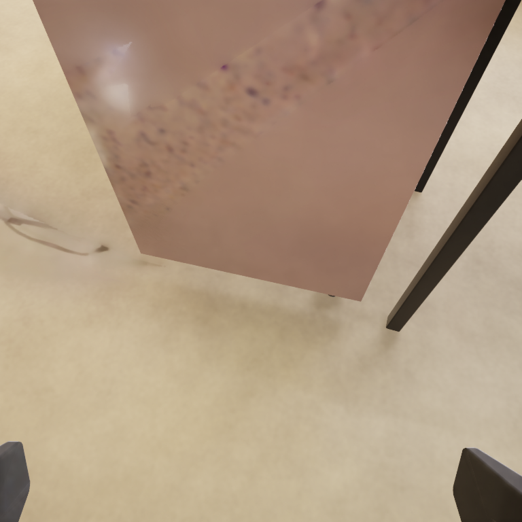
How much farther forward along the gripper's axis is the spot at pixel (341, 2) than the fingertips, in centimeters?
40 cm

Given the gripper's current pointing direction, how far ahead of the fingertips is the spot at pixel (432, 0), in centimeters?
38 cm

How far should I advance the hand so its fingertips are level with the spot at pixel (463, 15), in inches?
15 in

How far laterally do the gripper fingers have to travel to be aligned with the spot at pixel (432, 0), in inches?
7 in right

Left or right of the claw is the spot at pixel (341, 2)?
right

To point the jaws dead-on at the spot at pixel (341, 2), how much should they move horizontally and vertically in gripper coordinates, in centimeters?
9 cm right / 15 cm up

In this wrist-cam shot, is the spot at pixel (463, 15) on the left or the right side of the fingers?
right

